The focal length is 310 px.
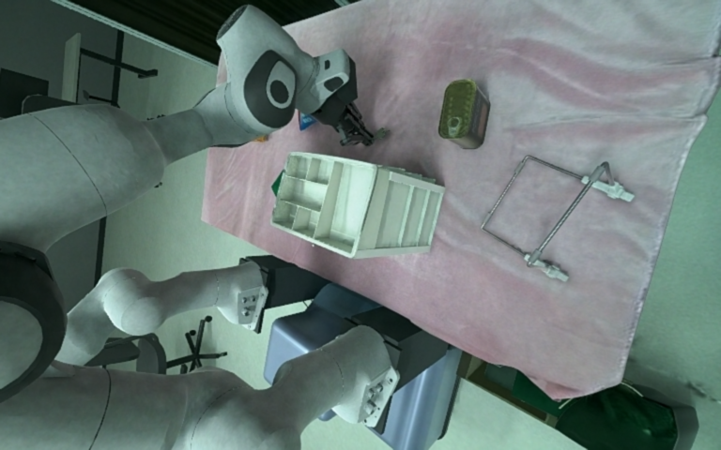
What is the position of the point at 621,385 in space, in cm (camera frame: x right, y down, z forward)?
(64.9, 40.1, 76.2)

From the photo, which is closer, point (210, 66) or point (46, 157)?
point (46, 157)

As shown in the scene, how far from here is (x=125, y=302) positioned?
0.676 meters

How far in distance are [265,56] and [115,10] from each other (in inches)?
44.05

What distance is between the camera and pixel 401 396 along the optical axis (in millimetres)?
1065

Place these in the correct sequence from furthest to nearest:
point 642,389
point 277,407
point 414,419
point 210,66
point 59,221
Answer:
point 210,66, point 414,419, point 642,389, point 277,407, point 59,221

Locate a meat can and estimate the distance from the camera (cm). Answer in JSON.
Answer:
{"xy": [456, 123], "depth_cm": 51.2}

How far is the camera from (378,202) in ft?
1.487

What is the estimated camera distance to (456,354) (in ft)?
3.536

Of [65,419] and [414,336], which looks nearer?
[65,419]

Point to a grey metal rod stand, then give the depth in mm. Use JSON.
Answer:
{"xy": [619, 190], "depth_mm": 430}

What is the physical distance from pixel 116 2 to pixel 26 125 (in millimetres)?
1233

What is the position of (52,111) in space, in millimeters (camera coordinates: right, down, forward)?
(-284, -105, 282)

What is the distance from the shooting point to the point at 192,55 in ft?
4.293

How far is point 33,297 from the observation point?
22.6 cm

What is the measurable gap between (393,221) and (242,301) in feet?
2.085

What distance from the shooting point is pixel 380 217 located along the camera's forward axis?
46.6 cm

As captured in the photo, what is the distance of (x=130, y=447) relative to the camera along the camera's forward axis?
1.025ft

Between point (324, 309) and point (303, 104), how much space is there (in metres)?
0.694
